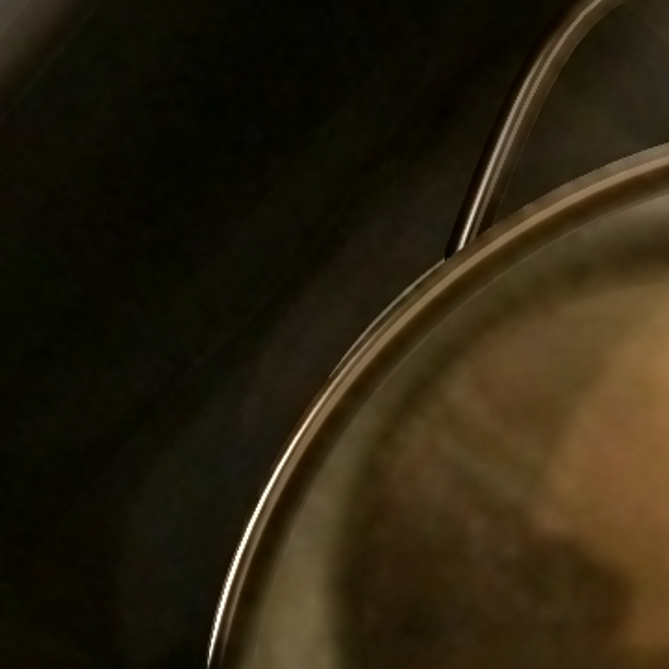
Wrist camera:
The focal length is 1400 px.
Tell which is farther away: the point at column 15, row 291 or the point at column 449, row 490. The more distant is the point at column 449, row 490.
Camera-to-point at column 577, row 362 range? Roughly 0.179 m from the viewpoint.
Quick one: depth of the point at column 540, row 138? The point at column 540, row 138 sits about 0.177 m away.
